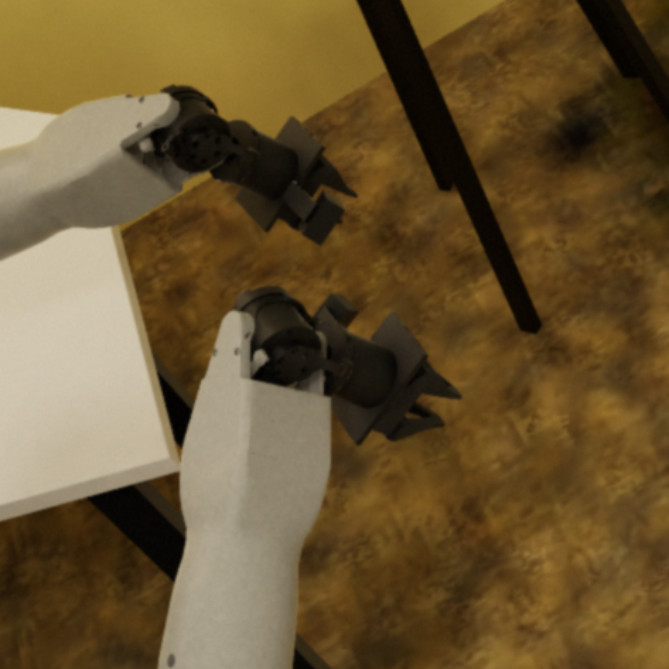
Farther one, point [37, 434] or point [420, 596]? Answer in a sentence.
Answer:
Depth comparison of point [37, 434] and point [420, 596]: the farther is point [420, 596].
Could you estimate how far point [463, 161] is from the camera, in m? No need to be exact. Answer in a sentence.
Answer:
The scene depth at point [463, 161] is 2.7m.
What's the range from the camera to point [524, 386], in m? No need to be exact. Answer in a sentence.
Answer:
Point [524, 386] appears at a camera distance of 2.9m.
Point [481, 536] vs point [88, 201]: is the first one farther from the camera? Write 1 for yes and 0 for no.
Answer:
1
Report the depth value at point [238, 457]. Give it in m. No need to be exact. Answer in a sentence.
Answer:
The camera is separated from point [238, 457] by 1.5m.
